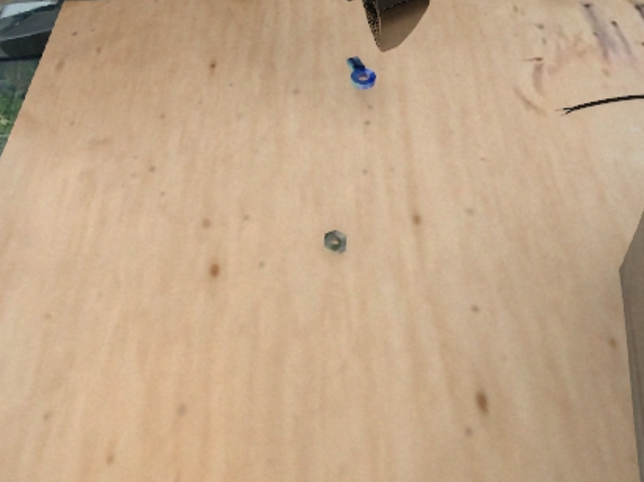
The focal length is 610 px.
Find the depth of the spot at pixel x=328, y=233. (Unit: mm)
314
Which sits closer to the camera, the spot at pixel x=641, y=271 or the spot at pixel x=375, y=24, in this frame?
spot at pixel x=641, y=271
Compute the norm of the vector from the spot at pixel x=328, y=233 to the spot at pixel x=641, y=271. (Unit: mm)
138
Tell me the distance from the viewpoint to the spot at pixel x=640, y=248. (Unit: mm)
275
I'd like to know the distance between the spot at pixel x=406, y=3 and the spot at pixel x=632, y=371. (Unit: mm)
191
